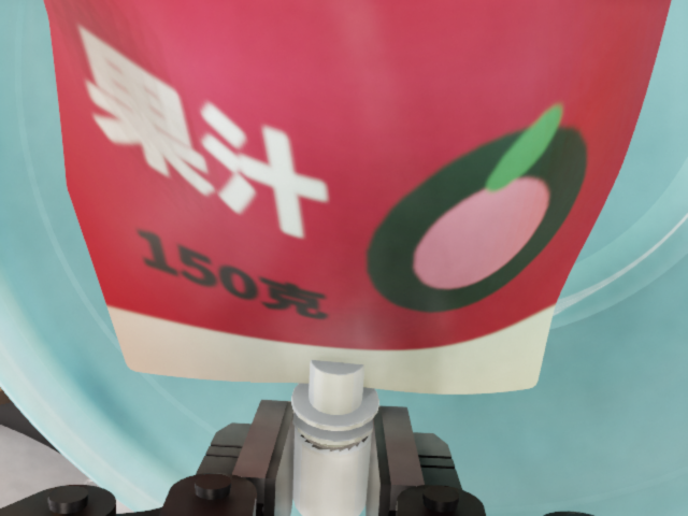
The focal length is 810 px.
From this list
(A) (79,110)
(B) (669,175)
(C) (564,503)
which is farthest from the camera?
(B) (669,175)

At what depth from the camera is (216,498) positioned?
0.109 metres

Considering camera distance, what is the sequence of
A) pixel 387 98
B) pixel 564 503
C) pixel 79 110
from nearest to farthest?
pixel 387 98 → pixel 79 110 → pixel 564 503

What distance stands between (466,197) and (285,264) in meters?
0.030

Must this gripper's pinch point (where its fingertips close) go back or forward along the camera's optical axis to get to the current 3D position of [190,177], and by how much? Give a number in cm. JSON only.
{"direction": "back", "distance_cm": 3.2}

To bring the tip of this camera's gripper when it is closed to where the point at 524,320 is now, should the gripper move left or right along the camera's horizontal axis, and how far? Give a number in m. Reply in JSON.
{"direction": "right", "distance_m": 0.033}

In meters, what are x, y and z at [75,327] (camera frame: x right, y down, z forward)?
(-0.067, 0.017, 0.203)

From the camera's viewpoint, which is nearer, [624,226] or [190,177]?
[190,177]

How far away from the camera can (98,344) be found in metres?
0.207

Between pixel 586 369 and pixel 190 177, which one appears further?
pixel 586 369

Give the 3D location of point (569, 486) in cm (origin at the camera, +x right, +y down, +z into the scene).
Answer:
(6.3, 6.4, 22.5)

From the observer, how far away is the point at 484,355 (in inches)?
5.52

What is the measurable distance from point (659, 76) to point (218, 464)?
0.558 ft

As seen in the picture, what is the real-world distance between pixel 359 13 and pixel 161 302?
65 mm

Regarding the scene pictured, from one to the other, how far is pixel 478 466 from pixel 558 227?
13.0 cm

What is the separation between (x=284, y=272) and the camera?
123mm

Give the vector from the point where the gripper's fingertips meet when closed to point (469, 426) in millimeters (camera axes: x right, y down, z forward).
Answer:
(41, 13, 97)

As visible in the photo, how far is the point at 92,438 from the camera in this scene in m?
0.201

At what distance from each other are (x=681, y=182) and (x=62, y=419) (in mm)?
187

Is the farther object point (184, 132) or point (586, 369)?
point (586, 369)

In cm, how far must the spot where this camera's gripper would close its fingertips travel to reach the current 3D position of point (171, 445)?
7.7

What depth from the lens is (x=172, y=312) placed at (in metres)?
0.140

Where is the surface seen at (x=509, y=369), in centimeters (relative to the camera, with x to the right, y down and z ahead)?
(2.9, 2.0, 14.3)

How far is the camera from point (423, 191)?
10.8 cm

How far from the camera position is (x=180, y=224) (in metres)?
0.126

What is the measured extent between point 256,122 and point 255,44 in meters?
0.010

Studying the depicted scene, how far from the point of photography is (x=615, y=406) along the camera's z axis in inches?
9.30
